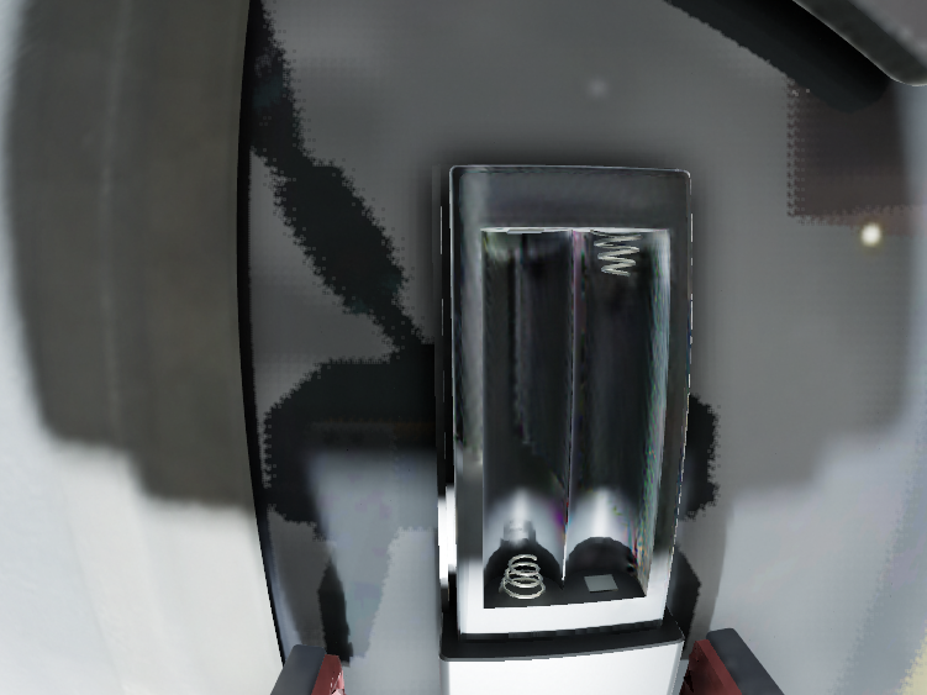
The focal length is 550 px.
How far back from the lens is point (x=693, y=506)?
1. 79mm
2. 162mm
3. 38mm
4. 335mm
1. 79mm

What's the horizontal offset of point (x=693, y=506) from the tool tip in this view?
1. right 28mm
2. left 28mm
1. right 28mm

